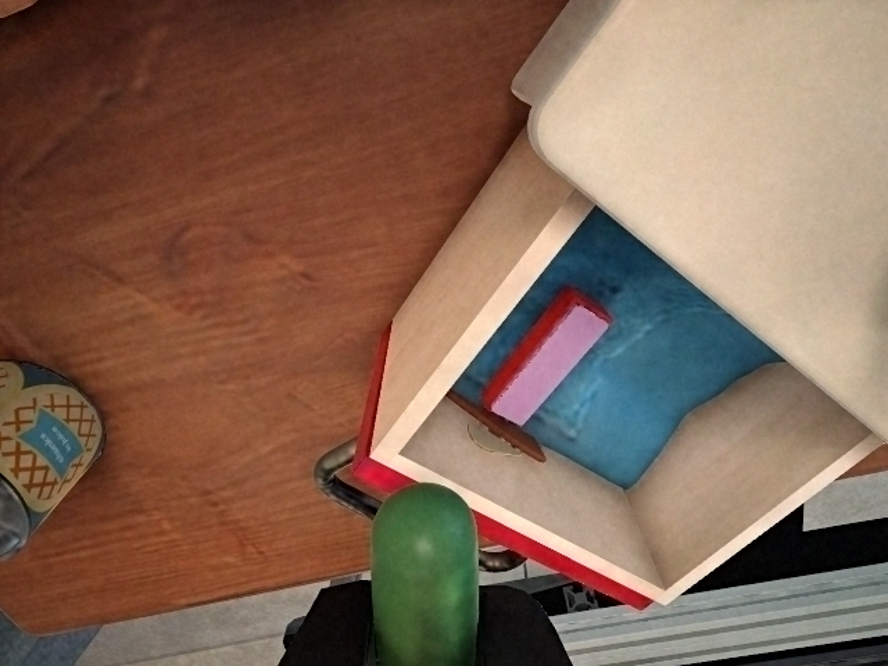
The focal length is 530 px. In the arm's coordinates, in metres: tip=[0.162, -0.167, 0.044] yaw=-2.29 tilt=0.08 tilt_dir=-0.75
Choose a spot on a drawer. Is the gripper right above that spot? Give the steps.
Drawer: at (695, 498)
Spot straight below the gripper: (433, 381)
Error right in the image ≈ 0.089 m
Error up in the image ≈ -0.034 m
Image right, in the arm's axes = (cos(yaw), sin(yaw)) = (cos(-2.29), sin(-2.29)) = (-0.659, -0.752)
Image up, in the arm's axes = (-sin(yaw), cos(yaw)) = (0.752, -0.659)
Move = error right × image right + error up × image up = 0.089 × (-0.659, -0.752) + (-0.034) × (0.752, -0.659) = (-0.084, -0.045) m
Target = tip + move = (0.162, -0.167) + (-0.084, -0.045) = (0.078, -0.212) m
Distance to move = √((-0.084)² + (-0.045)²) = 0.095 m
Lined up (within 0.02 m)? 0.095 ≥ 0.02, so no
